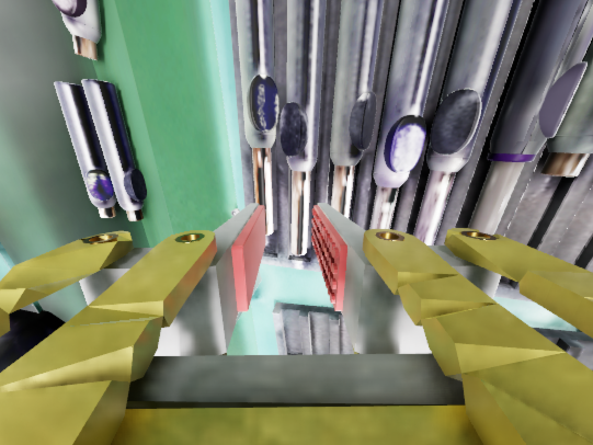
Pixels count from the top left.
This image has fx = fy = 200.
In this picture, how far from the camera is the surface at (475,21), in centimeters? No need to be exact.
12 cm
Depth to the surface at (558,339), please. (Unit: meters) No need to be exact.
0.21 m
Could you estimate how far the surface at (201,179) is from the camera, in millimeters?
233 mm
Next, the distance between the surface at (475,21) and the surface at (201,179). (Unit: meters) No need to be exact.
0.25 m
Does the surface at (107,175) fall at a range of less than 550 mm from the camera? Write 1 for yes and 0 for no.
1
